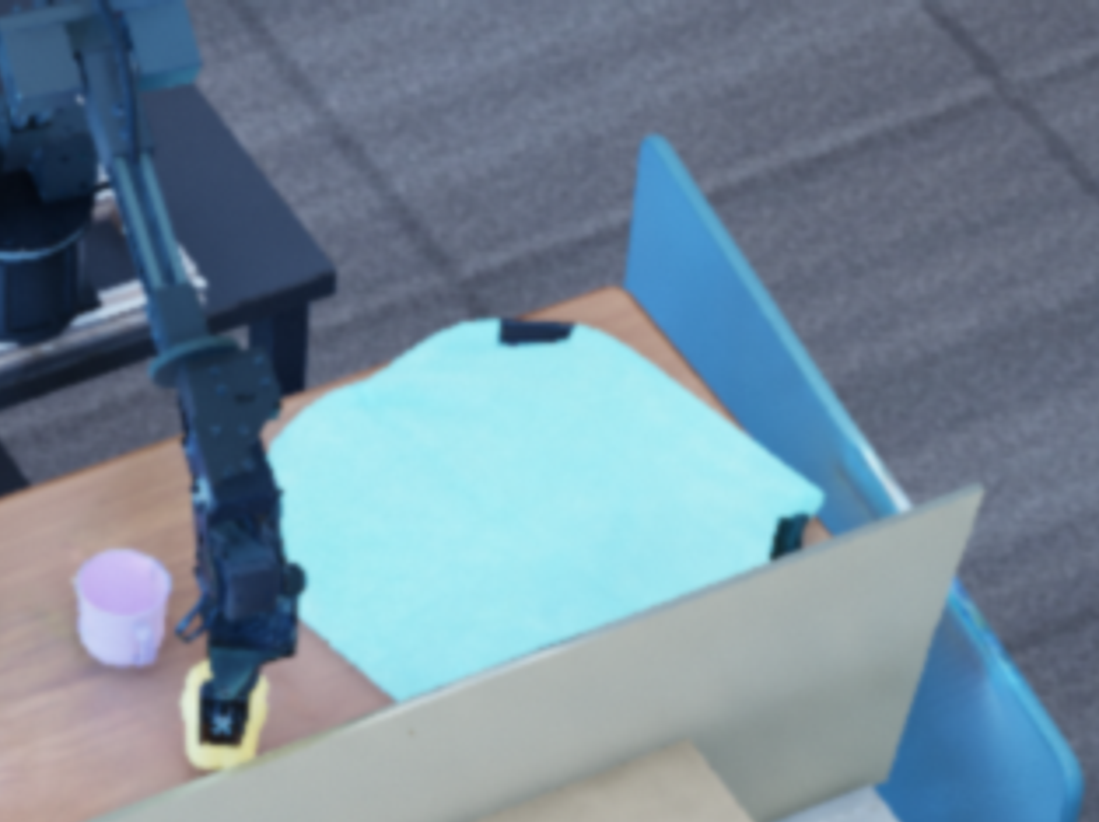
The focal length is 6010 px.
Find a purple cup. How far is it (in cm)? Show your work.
Location: (110, 592)
Endpoints: (124, 550), (124, 663)
Span in pixels = 663 - 550 = 113 px
Physical span ≈ 6.4 cm
Depth = focal length · physical span / span in pixels = 6010 · 6.4 / 113 = 340.4 cm
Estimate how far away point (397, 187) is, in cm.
462.6
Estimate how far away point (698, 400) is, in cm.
350.0
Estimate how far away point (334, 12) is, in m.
4.754
